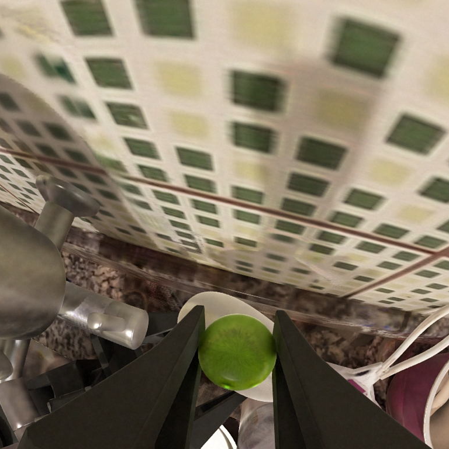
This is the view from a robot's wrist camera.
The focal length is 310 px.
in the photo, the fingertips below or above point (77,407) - above
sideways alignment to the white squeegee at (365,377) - 111 mm right
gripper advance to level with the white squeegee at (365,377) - 80 mm
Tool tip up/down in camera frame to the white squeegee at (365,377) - down
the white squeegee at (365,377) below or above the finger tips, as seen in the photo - below
